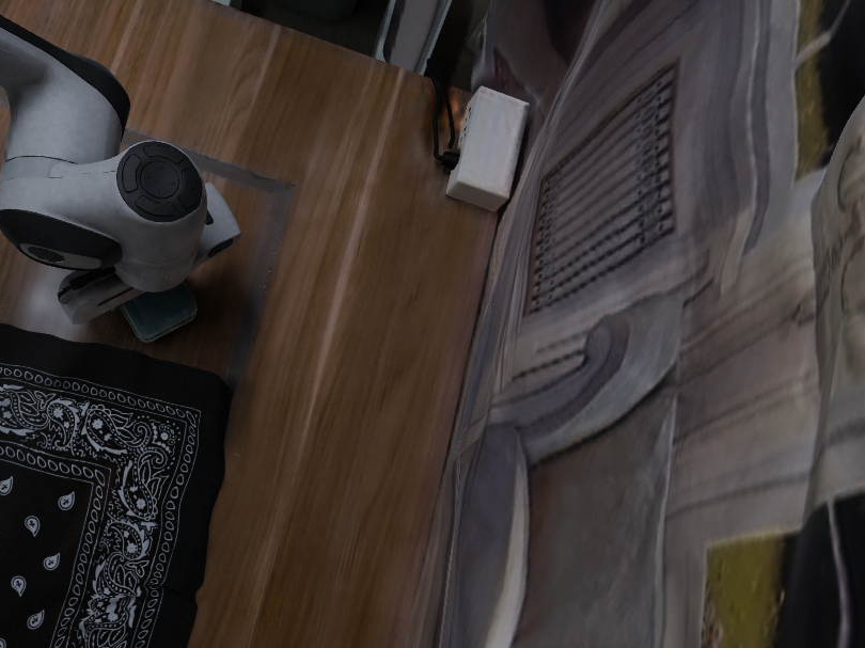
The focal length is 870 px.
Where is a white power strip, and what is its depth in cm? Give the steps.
Position in the image: (484, 184)
Edge pixels: (452, 197), (476, 90)
Apparent size = √((476 − 452)² + (197 − 90)²) = 110 px
Real size ≈ 14.2 cm
Depth = focal length × real size ÷ apparent size = 870 × 14.2 ÷ 110 = 112.3 cm
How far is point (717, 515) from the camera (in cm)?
45.0
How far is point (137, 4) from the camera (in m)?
1.096
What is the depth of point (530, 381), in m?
0.726
